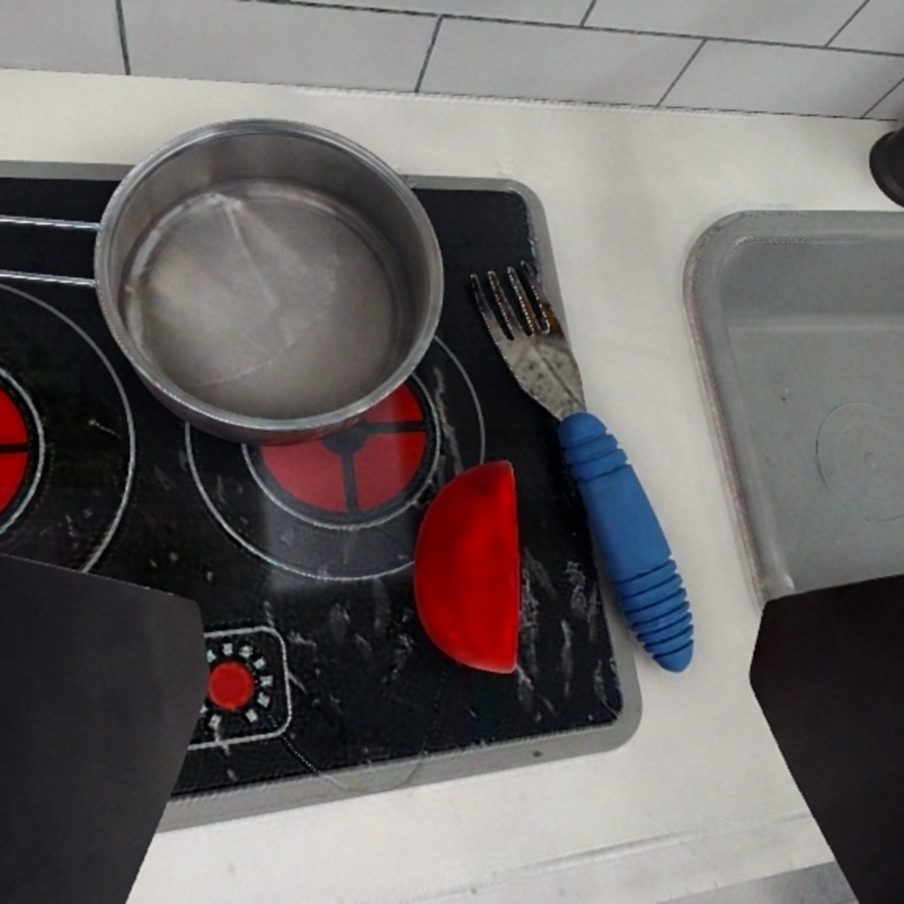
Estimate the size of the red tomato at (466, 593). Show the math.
Real size ~ 5.1 cm
Opposite edges: (466, 470), (466, 665)
Size in pixels = 665 - 470 = 195 px
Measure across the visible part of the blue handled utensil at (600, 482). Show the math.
Real size ~ 11.7 cm
Opposite edges: (530, 335), (687, 666)
Size in pixels = sqrt((687 - 530)**2 + (666 - 335)**2) = 366 px
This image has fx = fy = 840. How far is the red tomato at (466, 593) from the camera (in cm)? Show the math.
Depth = focal length * real size / size in pixels = 840 * 5.1 / 195 = 22.0 cm
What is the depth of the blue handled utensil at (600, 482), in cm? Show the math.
Depth = focal length * real size / size in pixels = 840 * 11.7 / 366 = 26.9 cm
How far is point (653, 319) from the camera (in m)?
0.30
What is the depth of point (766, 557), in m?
0.28
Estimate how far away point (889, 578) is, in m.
0.07
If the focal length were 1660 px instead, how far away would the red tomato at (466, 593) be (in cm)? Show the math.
Depth = focal length * real size / size in pixels = 1660 * 5.1 / 195 = 43.4 cm
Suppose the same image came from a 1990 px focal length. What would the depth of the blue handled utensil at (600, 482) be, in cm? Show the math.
Depth = focal length * real size / size in pixels = 1990 * 11.7 / 366 = 63.6 cm
